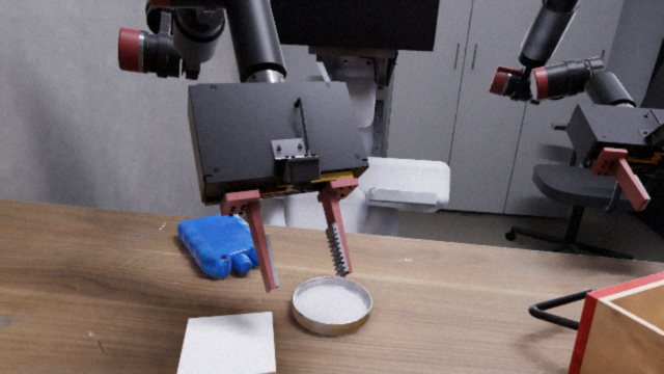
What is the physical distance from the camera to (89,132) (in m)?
1.212

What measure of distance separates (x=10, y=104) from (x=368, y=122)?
82.2cm

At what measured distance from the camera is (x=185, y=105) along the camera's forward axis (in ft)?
5.791

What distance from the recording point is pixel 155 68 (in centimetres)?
63.0

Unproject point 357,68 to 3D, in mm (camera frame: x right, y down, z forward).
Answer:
(59, -275, 959)

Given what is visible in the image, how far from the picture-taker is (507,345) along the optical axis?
412 millimetres

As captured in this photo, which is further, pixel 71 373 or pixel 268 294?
pixel 268 294

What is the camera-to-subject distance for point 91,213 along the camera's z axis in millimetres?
650

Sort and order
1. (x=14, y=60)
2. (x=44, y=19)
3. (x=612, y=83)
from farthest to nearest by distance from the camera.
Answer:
1. (x=44, y=19)
2. (x=14, y=60)
3. (x=612, y=83)

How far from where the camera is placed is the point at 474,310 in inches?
18.18

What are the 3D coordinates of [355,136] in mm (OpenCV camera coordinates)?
(21, -45, 366)

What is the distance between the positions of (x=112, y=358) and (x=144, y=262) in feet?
0.547

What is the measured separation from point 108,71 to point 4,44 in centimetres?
35.0

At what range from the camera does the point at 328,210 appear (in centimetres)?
35.5

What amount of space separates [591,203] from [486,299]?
1.740 m

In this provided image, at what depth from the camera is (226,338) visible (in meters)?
0.313

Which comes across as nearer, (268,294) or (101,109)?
(268,294)

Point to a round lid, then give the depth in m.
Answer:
(311, 303), 0.457 m
